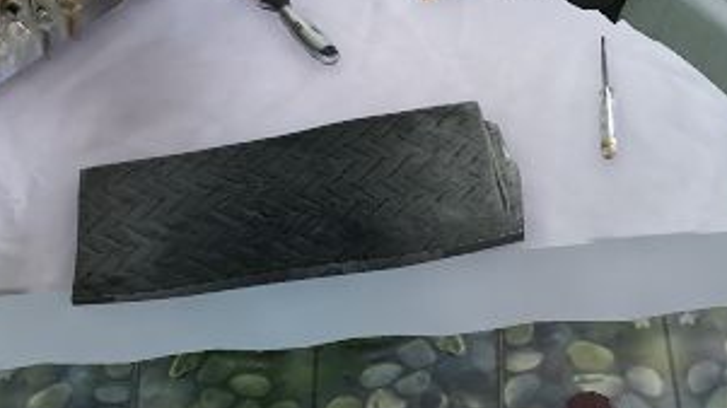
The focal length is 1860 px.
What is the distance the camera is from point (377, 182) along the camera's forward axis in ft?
4.47

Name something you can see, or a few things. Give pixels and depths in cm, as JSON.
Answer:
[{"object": "dark grey slab", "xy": [414, 196], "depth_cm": 134.5}, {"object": "paint brush", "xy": [278, 3], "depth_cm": 156.9}]

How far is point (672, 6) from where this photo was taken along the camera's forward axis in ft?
3.71

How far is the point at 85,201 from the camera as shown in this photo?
4.552 ft

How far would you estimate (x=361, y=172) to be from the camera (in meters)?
1.37

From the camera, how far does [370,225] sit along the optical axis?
1.32 meters

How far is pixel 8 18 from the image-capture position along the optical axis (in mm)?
1522

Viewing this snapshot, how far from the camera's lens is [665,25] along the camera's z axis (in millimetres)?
1145

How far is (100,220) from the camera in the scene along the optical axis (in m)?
1.37
